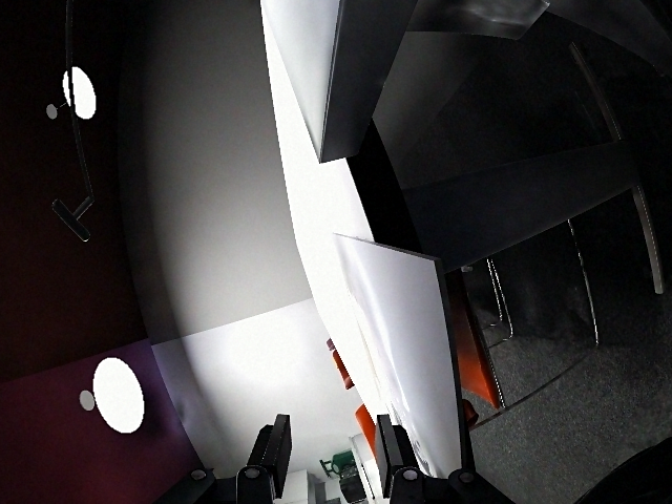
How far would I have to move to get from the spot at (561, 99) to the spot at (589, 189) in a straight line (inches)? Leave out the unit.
19.0
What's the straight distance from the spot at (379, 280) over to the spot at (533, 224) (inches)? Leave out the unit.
9.0
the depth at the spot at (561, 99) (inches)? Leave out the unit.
21.5
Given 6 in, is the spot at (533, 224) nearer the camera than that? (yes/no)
No
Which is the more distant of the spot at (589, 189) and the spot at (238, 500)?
spot at (589, 189)
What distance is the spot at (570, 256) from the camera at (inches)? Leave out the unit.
27.4
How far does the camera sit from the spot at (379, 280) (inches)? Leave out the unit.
6.6
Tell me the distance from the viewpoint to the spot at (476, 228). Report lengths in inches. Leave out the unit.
10.4
